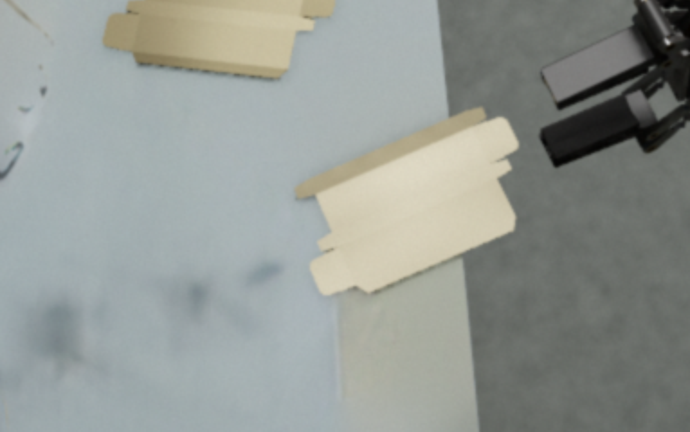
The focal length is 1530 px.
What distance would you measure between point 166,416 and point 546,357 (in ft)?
2.66

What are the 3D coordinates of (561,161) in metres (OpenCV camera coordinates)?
(0.128, -0.032, 0.915)

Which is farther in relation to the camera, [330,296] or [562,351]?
[562,351]

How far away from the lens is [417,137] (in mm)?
926

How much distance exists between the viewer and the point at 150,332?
908mm

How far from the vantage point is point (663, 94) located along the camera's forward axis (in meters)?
1.72

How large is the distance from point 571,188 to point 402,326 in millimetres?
839

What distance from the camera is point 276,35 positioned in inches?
38.01

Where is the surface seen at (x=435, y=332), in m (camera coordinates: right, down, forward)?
(0.052, 0.067, 0.887)

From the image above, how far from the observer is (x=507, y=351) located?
1639 mm

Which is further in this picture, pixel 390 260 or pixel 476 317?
pixel 476 317

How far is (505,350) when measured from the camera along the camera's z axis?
1.64m

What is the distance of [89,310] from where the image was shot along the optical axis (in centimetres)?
91.7

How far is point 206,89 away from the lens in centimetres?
96.0

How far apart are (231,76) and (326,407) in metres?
0.22

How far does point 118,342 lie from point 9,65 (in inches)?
8.05

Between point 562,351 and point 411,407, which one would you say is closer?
point 411,407
